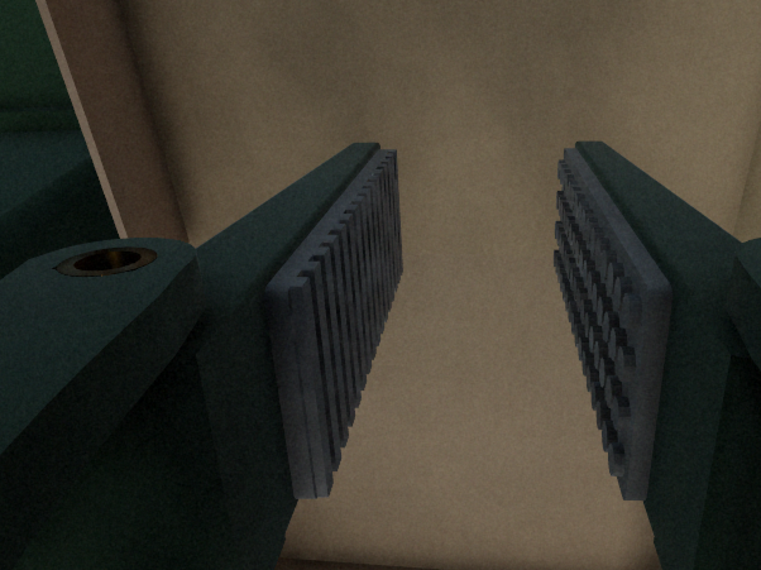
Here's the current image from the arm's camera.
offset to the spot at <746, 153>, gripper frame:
right: 2 inches, up: 0 inches and forward: 2 inches
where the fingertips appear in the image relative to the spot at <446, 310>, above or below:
above
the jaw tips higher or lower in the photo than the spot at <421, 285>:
higher
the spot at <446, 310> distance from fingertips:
3 inches
